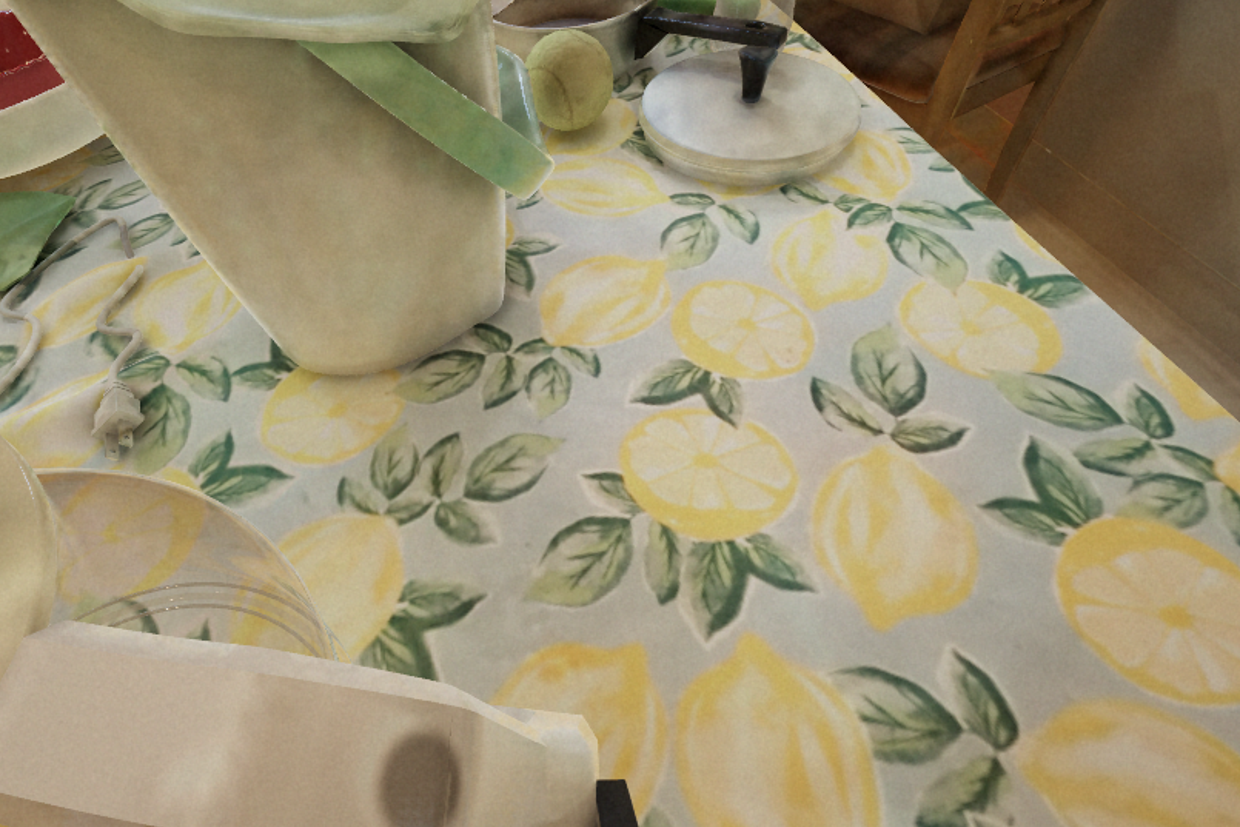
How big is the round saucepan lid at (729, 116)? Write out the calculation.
Physical size ~ 15.0 cm
Endpoints: (638, 116), (860, 116)
Size in pixels = 860 - 638 = 222 px
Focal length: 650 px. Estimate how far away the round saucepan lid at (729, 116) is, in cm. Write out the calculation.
Distance = focal length * physical size / size in pixels = 650 * 15.0 / 222 = 43.9 cm
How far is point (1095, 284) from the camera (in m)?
1.360
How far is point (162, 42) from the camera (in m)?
0.210
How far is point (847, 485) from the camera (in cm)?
30.0
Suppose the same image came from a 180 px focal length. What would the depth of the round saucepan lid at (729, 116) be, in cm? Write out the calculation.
Distance = focal length * physical size / size in pixels = 180 * 15.0 / 222 = 12.2 cm
